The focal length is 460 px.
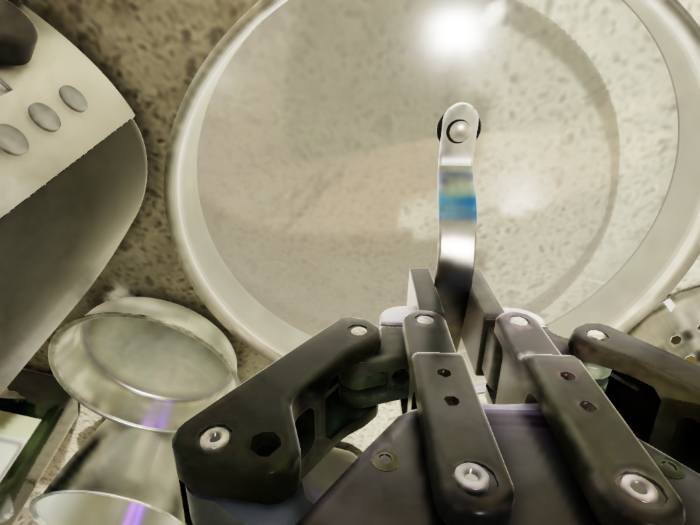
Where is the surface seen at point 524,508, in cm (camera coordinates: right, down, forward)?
(2.8, 4.0, 7.4)

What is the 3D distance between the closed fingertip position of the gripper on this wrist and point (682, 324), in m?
0.193

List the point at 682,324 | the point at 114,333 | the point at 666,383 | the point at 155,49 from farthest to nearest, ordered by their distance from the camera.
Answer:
the point at 114,333 > the point at 682,324 > the point at 155,49 > the point at 666,383

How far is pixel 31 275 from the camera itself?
0.520ft

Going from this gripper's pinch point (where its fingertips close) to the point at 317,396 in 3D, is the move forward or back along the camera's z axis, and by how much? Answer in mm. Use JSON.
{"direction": "back", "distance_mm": 66}

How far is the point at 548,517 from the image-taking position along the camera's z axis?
7.2 centimetres

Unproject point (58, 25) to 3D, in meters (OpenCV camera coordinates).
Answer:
(-0.133, -0.108, 0.209)

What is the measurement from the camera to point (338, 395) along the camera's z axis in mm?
130

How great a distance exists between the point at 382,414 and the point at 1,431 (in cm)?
27.8

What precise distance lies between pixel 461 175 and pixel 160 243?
203 mm

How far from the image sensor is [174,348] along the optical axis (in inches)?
13.34

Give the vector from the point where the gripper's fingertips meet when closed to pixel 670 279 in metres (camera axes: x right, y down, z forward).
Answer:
(0.110, -0.003, 0.036)

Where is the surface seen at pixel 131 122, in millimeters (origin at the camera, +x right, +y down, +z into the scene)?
(-104, -67, 219)

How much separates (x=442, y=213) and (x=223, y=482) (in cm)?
9.9

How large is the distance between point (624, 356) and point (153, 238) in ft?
0.835

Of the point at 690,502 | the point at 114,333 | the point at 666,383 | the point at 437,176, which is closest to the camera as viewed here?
the point at 690,502

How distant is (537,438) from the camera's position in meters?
0.088

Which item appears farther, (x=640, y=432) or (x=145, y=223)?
(x=145, y=223)

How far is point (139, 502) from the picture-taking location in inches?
12.30

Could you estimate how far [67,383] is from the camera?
330 millimetres

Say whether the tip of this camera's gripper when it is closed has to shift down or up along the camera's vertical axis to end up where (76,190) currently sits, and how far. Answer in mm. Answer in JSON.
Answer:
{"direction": "up", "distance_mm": 39}

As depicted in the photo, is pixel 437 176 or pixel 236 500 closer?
pixel 236 500

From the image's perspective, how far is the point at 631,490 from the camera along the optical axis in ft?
0.228

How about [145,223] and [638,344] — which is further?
[145,223]

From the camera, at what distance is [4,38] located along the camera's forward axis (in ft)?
0.531

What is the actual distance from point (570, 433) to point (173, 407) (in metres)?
0.354

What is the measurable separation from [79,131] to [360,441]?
32.7 centimetres
